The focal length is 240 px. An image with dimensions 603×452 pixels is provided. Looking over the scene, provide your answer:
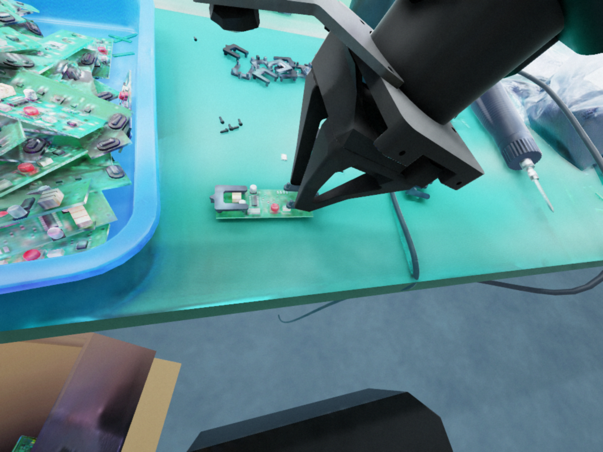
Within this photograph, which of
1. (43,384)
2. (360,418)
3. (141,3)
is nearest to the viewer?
(141,3)

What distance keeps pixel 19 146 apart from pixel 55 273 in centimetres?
10.5

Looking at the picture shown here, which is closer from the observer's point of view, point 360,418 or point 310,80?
point 310,80

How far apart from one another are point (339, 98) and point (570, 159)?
1.419 ft

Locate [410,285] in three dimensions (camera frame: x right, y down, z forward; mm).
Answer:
(88, 48, 195)

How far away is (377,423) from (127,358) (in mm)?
512

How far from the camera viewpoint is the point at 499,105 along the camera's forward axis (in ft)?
1.07

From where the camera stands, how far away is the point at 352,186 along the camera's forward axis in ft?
0.53

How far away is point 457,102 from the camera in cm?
10.3

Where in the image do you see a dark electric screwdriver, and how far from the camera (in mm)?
(513, 143), 295 mm

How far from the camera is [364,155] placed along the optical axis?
115 mm

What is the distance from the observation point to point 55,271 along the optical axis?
0.11m

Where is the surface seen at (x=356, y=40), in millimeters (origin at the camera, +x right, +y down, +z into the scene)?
(19, -65, 86)

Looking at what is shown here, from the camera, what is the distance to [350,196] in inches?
6.51

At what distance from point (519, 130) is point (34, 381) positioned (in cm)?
80.6

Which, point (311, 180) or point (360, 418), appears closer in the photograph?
point (311, 180)

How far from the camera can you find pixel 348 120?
0.346 ft

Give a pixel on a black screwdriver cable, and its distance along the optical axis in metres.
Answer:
(574, 120), 0.311 metres

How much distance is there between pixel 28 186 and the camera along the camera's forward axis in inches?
5.45
